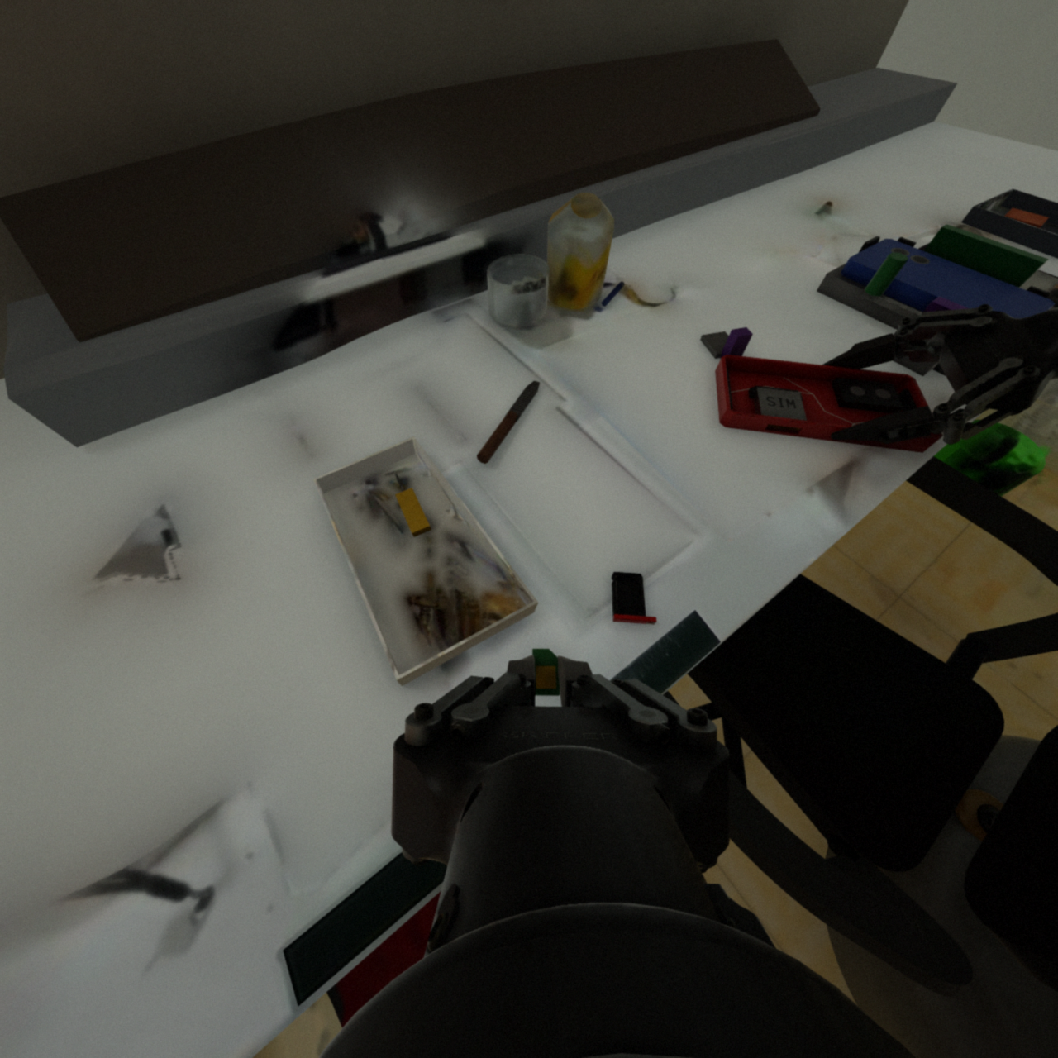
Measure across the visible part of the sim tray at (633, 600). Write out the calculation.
Actual span ~ 3.6 cm
Endpoints: (633, 573), (633, 623)
Span in pixels = 623 - 573 = 50 px
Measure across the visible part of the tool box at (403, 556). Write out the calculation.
Actual span ~ 9.0 cm
Endpoints: (356, 583), (474, 517)
Span in pixels = sqrt((474 - 356)**2 + (583 - 517)**2) = 135 px
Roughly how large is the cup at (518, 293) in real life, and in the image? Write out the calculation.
Actual span ~ 8.1 cm
Endpoints: (518, 253), (518, 326)
Span in pixels = 326 - 253 = 73 px
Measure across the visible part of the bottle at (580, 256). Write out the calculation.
Actual span ~ 6.4 cm
Endpoints: (547, 256), (608, 257)
Span in pixels = sqrt((608 - 547)**2 + (257 - 256)**2) = 61 px
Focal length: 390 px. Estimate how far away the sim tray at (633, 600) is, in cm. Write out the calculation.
Distance from the camera = focal length * actual span / span in pixels = 390 * 3.6 / 50 = 28.1 cm
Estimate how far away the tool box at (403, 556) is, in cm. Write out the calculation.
Distance from the camera = focal length * actual span / span in pixels = 390 * 9.0 / 135 = 26.0 cm
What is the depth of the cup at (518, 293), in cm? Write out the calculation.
Distance from the camera = focal length * actual span / span in pixels = 390 * 8.1 / 73 = 43.3 cm
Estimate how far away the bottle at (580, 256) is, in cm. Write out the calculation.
Distance from the camera = focal length * actual span / span in pixels = 390 * 6.4 / 61 = 40.9 cm
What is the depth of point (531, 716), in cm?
12.6
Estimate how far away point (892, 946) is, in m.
0.33
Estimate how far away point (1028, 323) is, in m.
0.29
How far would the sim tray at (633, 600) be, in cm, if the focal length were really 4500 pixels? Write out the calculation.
Distance from the camera = focal length * actual span / span in pixels = 4500 * 3.6 / 50 = 324.0 cm
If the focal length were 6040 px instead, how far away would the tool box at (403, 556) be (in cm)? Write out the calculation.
Distance from the camera = focal length * actual span / span in pixels = 6040 * 9.0 / 135 = 402.7 cm
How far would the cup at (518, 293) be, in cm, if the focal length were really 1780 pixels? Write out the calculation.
Distance from the camera = focal length * actual span / span in pixels = 1780 * 8.1 / 73 = 197.5 cm
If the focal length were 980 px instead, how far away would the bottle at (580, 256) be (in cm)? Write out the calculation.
Distance from the camera = focal length * actual span / span in pixels = 980 * 6.4 / 61 = 102.8 cm
